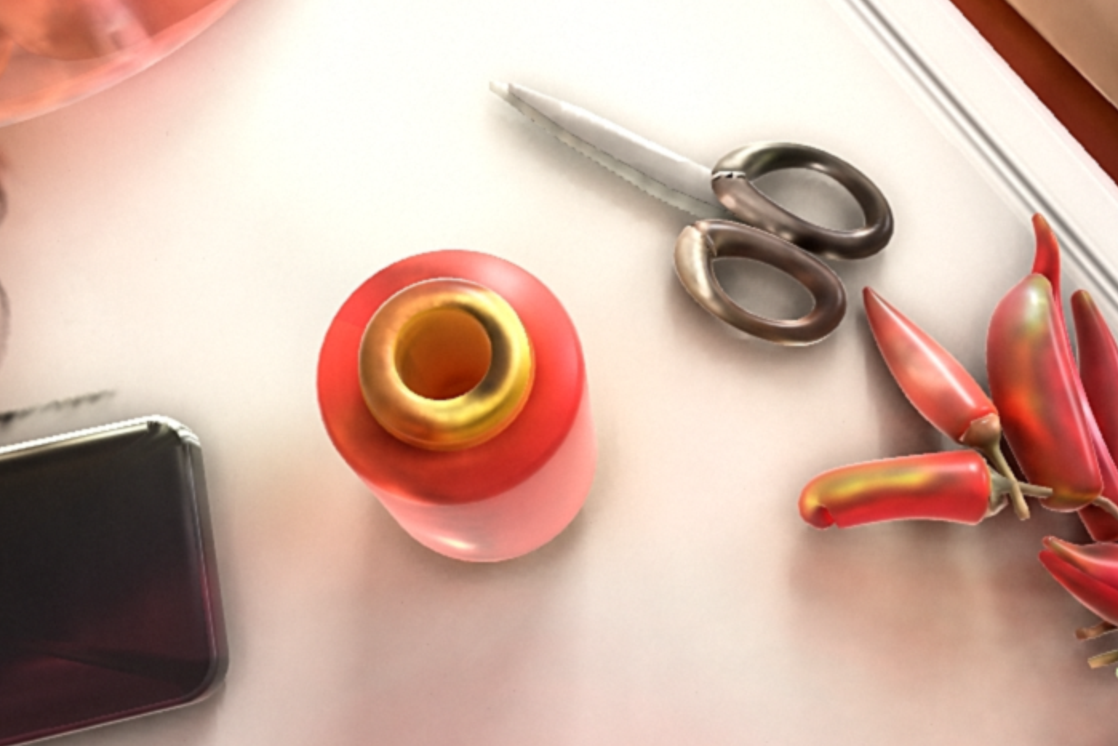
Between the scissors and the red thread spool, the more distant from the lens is the scissors.
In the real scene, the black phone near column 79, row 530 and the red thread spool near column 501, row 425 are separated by 0.15m, point to point.
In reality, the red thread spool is 0.05m wide.
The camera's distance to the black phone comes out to 0.27m.
